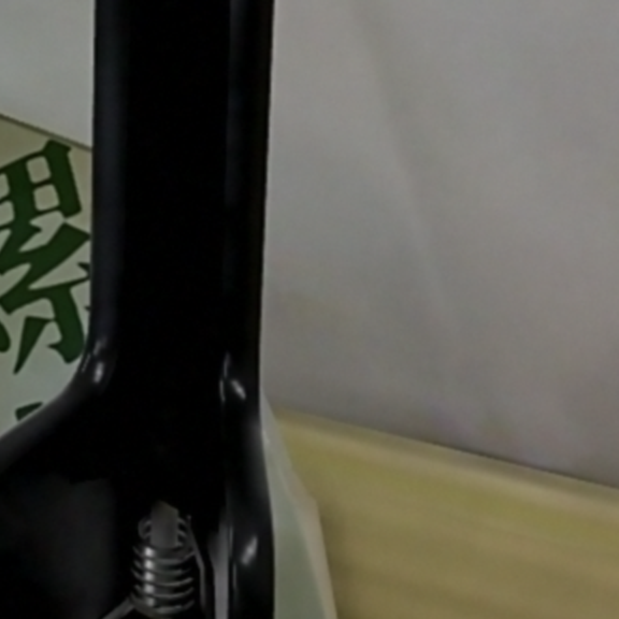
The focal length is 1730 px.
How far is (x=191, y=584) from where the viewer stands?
12.9 centimetres

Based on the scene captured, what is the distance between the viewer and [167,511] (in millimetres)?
126

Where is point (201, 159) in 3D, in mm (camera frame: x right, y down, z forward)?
(-8, -11, 128)

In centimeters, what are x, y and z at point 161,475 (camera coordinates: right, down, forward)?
(-1.0, 1.2, 12.1)

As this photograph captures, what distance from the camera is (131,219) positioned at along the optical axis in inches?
4.68

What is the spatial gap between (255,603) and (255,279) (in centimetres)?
2.4

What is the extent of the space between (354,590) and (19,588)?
33.4 cm

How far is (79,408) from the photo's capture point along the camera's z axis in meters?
0.119

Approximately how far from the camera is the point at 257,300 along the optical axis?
119 mm

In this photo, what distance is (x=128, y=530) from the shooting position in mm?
131

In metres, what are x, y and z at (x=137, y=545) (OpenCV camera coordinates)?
(-0.013, 0.017, 0.127)

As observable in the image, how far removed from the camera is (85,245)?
345 mm

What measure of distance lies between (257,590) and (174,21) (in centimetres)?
3.9

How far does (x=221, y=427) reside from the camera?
11.8 cm

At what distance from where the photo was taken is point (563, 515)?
44.6 cm
